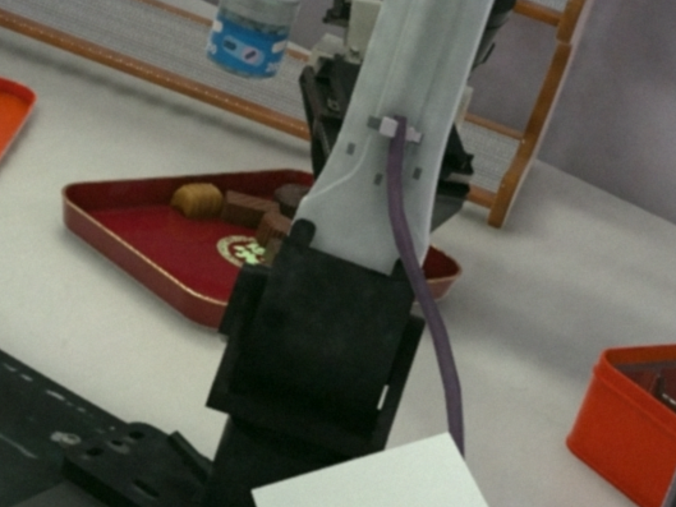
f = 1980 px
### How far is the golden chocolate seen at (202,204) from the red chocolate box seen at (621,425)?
0.334 m

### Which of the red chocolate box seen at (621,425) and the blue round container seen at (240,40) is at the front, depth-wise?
the red chocolate box

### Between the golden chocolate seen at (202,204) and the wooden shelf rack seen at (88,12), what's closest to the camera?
the golden chocolate

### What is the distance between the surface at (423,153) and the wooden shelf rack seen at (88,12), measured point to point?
0.760 m

